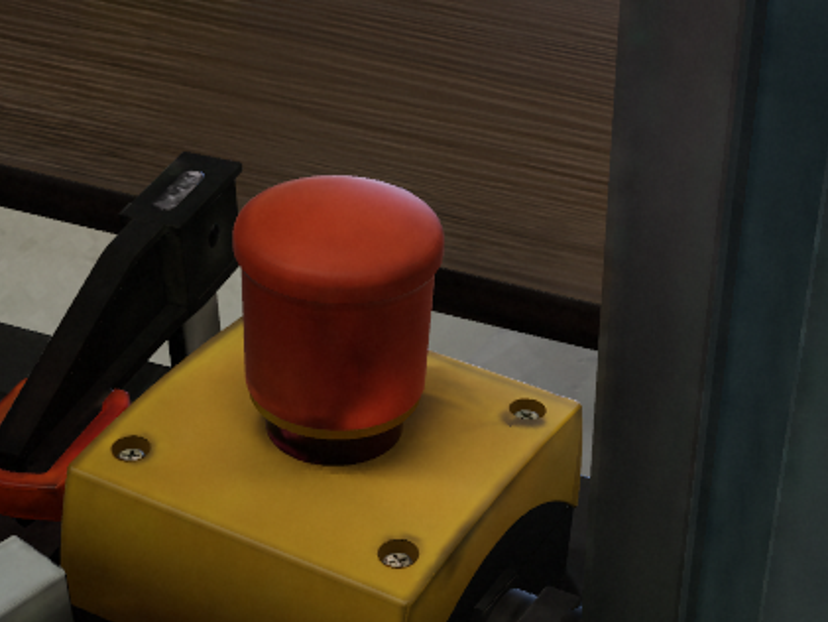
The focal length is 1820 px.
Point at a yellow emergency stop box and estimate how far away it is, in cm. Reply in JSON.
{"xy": [227, 524], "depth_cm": 32.7}
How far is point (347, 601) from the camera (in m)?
0.318
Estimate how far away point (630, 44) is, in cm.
14.9
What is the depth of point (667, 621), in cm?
18.7
